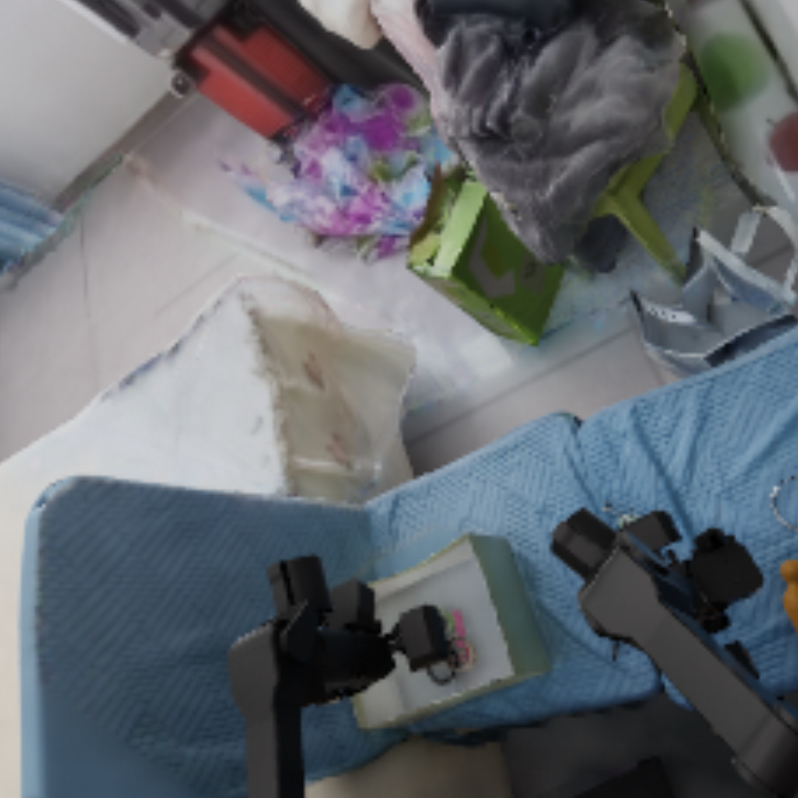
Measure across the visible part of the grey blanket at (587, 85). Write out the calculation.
Physical span ≈ 34.9 cm
Endpoints: (473, 177), (671, 19)
Span in pixels = √((671 − 473)² + (177 − 19)²) = 253 px
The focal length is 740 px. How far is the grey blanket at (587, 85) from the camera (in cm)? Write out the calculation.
Depth = focal length × physical span / span in pixels = 740 × 34.9 / 253 = 102.1 cm
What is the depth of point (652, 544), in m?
0.778
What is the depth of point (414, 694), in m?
1.054
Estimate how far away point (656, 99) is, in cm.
93.9
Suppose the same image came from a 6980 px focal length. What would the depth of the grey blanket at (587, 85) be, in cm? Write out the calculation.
Depth = focal length × physical span / span in pixels = 6980 × 34.9 / 253 = 962.9 cm
